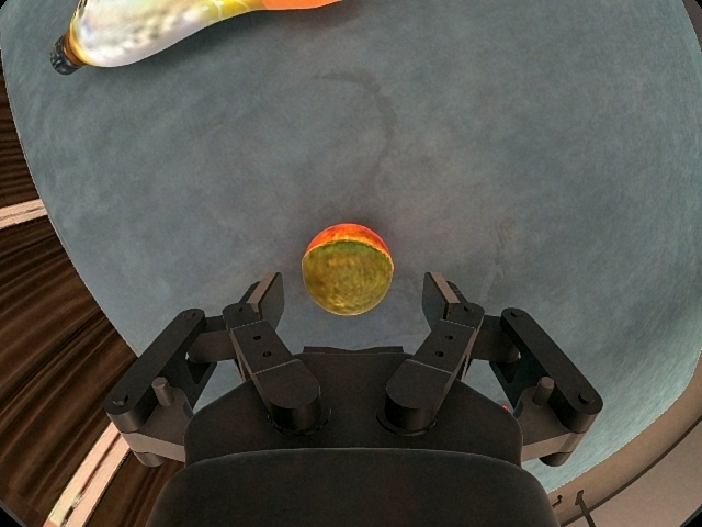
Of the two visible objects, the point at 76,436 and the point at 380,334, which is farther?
the point at 76,436

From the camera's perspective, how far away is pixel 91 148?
5.99 inches

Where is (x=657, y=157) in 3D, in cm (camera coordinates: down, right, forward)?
(-9.3, 27.0, 15.1)

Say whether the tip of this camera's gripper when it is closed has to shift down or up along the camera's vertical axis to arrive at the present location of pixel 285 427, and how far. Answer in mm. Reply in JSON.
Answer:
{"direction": "down", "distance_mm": 23}

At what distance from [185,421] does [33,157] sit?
0.294 m

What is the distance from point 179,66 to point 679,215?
0.451 meters

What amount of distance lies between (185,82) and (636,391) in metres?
0.597

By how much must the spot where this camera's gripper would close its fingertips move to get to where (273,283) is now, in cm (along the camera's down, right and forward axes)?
(-0.3, -3.7, -2.0)

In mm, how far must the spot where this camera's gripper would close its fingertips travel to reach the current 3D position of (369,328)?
58

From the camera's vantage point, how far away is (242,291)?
7.58 inches

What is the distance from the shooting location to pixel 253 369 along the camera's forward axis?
7.0cm

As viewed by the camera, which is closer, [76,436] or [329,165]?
[329,165]

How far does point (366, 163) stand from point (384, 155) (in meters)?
0.011

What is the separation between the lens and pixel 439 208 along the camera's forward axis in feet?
0.567

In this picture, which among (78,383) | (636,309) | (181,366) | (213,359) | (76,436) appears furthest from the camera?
(78,383)

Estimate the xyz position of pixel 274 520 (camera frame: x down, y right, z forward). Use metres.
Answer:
(0.024, -0.007, 0.020)

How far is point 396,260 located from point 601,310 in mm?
205

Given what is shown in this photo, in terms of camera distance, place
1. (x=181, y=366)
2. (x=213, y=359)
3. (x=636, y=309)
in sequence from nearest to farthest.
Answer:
(x=181, y=366) < (x=213, y=359) < (x=636, y=309)

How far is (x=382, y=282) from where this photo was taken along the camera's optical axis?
145mm

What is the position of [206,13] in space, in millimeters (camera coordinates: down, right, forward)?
(-124, -72, 99)

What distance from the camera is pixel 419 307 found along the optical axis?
19.7 cm

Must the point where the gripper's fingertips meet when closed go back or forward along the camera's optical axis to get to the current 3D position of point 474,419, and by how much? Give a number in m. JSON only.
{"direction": "back", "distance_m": 0.096}

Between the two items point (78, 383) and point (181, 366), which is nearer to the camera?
point (181, 366)

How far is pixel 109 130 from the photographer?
0.488ft

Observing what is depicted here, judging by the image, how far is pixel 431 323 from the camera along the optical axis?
0.443ft

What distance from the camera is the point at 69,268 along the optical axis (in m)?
0.443

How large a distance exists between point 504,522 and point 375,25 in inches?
7.83
